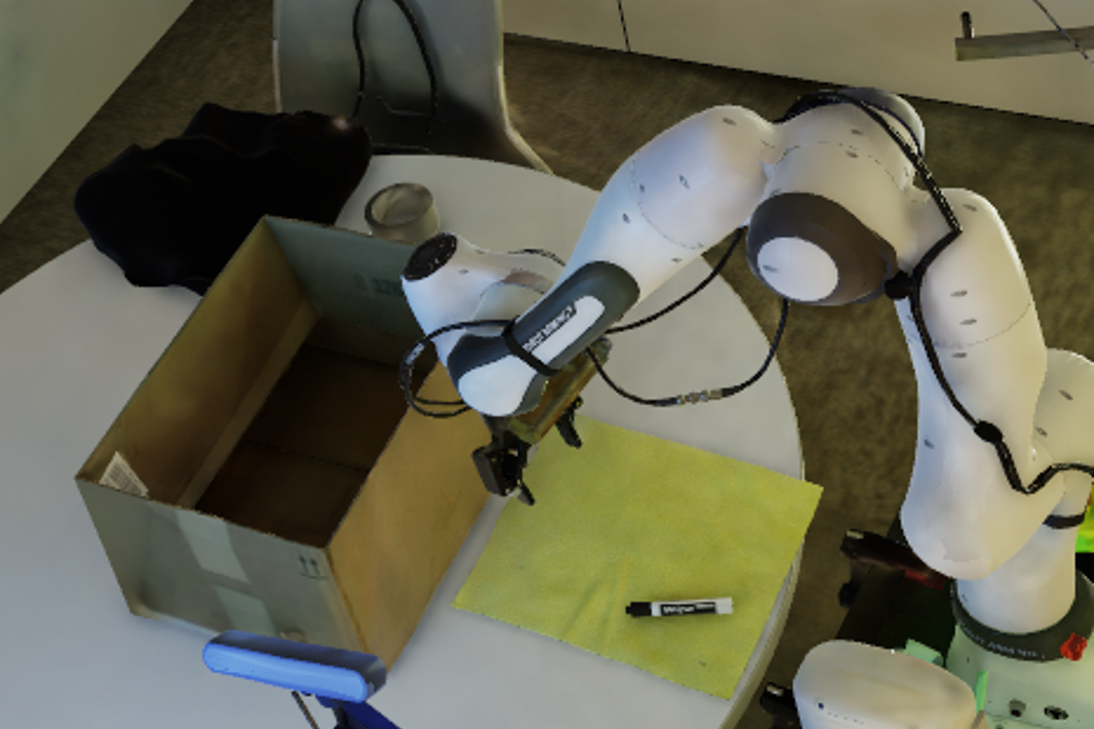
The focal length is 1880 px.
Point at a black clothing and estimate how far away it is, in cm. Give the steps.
Location: (172, 224)
Edges: (103, 253), (353, 117)
Size in the image = √((353 − 103)² + (253 − 117)²) = 285 px
Actual size ≈ 43.6 cm
Distance from the camera = focal length × actual size / size in the image = 1880 × 43.6 / 285 = 287.6 cm
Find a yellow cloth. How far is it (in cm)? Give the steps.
Location: (681, 525)
Edges: (508, 502), (777, 594)
Size in the image = √((777 − 508)² + (594 − 502)²) = 284 px
Actual size ≈ 35.8 cm
Distance from the camera = focal length × actual size / size in the image = 1880 × 35.8 / 284 = 237.0 cm
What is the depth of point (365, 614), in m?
2.158
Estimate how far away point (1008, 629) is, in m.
1.817
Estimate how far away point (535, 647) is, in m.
2.196
